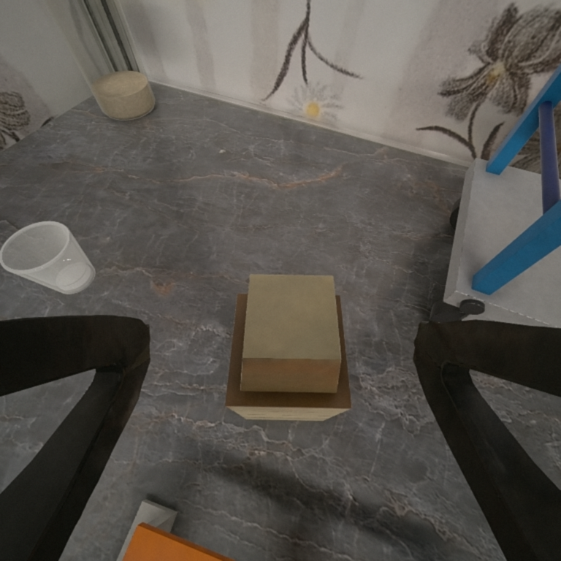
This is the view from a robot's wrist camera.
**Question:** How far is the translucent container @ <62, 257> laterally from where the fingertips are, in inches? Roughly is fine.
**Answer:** Maybe 6 in left.

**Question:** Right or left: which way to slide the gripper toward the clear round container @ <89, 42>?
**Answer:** Left, as far as I can tell.

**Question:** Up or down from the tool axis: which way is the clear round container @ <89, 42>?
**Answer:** It's up.

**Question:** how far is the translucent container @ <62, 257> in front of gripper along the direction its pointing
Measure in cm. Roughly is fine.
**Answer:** 11 cm from the fingertips.

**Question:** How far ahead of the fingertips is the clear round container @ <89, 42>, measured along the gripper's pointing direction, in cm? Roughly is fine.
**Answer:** Looks like 26 cm.

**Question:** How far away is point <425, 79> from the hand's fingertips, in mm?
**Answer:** The gap is 366 mm.

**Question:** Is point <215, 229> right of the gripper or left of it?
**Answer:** Left for point <215, 229>.

